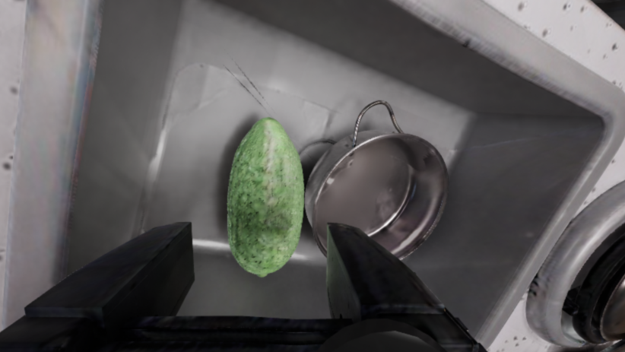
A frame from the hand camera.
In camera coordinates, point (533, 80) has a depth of 11 cm.
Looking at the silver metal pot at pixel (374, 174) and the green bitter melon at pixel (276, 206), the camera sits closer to the green bitter melon.
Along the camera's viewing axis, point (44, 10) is 5 cm out.
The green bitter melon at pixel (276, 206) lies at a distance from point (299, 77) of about 8 cm.
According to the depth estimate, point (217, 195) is 16 cm from the camera.
